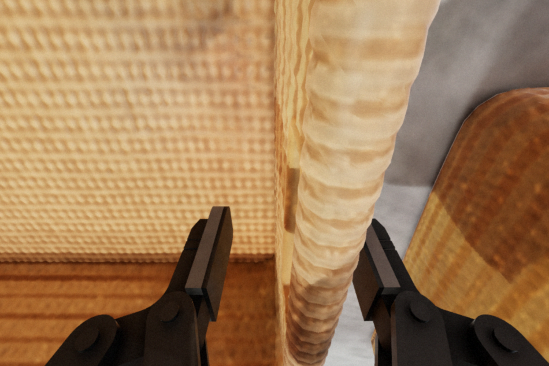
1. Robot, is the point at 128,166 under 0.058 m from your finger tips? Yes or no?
No.
